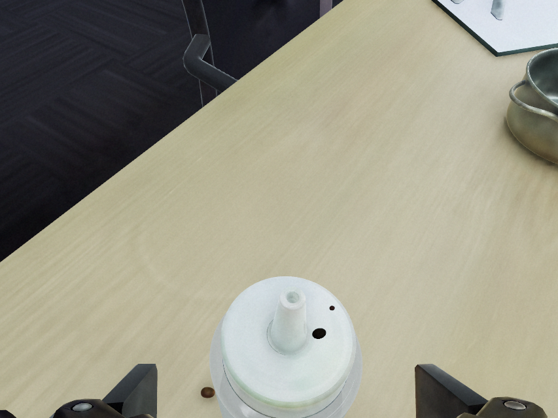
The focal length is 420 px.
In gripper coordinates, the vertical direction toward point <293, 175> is up.
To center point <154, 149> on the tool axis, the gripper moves 10.9 cm left and 13.6 cm up.
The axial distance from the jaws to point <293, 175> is 21.4 cm.
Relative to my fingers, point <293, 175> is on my right.
